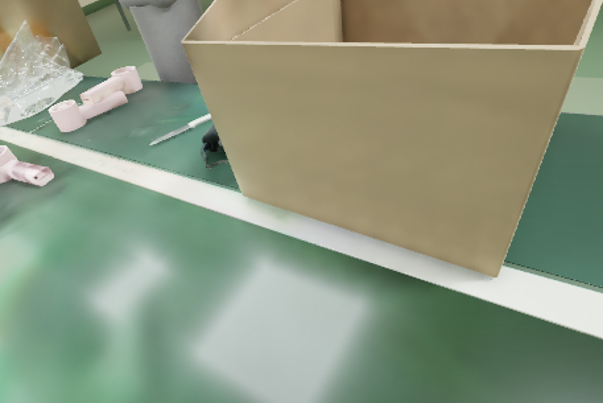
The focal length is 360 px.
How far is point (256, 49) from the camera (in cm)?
30.6
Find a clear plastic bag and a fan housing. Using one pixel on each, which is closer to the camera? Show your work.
Clear plastic bag: at (23, 73), depth: about 100.0 cm
Fan housing: at (128, 78), depth: about 88.1 cm
Comparison: 88.1 < 100.0
Closer to the camera: fan housing
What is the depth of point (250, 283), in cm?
39.8
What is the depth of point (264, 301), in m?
0.376
